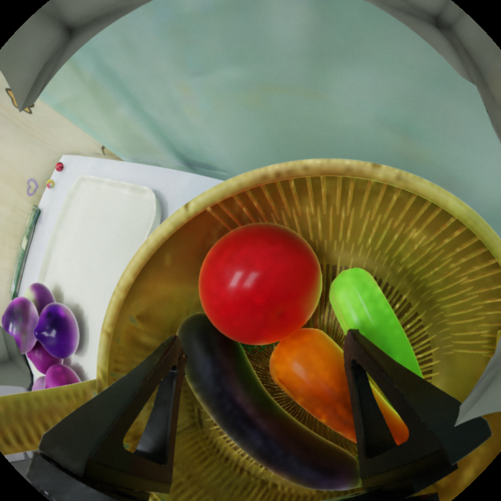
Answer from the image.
**How far in front of the tool tip does the dark purple onion at (60, 332) sit along the tool axis, ignoring sideways offset? Measure in mm. Tell me briefly.**
About 50mm, forward only.

**how far till the fingertips are even with the red toy tomato at (269, 267)
Measure in mm. Tell me briefly.**
Something like 19mm.

**Which way, and how far, should the hand shift sideways to be centered on the dark purple onion at (60, 332)? Measure in mm. Reply in plain English.**
239mm left to line up with the dark purple onion at (60, 332).

**Identify the one nearer the gripper fingertips: the surface at (240, 329) or the surface at (314, 246). Tell me briefly.**
The answer is the surface at (240, 329).

